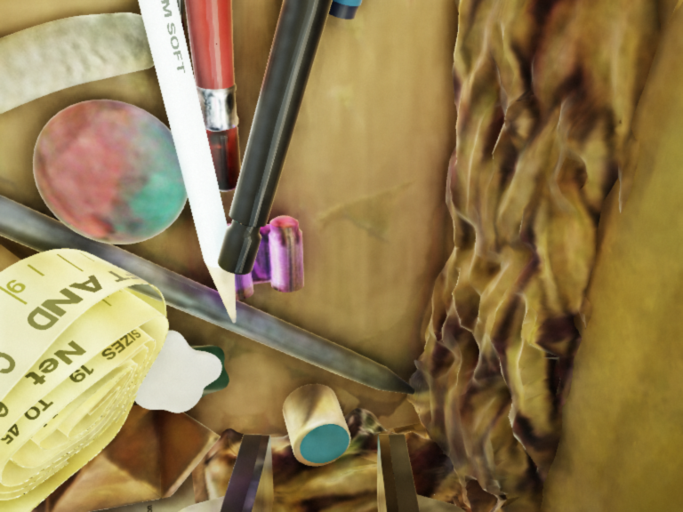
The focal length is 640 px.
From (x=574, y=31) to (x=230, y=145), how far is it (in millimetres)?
77

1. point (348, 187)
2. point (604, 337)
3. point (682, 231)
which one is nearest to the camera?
point (682, 231)

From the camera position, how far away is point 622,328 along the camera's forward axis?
11.9 cm

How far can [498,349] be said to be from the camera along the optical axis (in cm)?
15.5

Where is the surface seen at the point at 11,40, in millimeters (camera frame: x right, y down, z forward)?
(-68, -44, 131)

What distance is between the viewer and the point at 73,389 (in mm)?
135

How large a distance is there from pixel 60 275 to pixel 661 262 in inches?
4.62

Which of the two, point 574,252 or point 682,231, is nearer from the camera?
point 682,231

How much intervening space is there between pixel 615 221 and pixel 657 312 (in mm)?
18

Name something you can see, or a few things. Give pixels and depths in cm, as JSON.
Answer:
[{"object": "peg", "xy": [314, 437], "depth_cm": 19.1}, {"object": "black pen", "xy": [236, 256], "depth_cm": 14.8}, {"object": "white pencil", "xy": [183, 126], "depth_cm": 13.8}]

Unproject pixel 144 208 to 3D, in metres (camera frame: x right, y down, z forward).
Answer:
(-0.044, -0.011, 0.143)

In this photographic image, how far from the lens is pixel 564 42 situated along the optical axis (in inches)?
4.74

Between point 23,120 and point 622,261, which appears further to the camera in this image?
point 23,120

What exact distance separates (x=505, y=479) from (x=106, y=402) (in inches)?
4.07

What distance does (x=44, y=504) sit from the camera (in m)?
0.178

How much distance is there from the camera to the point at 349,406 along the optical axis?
21.6 centimetres

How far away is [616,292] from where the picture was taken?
0.120 metres

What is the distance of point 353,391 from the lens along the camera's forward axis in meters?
0.213
